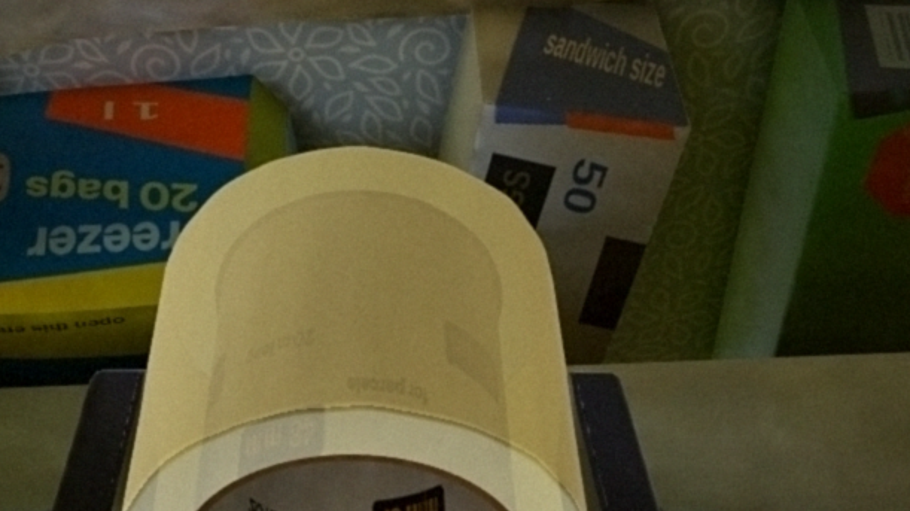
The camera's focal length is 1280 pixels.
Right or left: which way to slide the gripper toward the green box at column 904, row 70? right
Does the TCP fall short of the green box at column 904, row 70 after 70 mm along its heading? yes
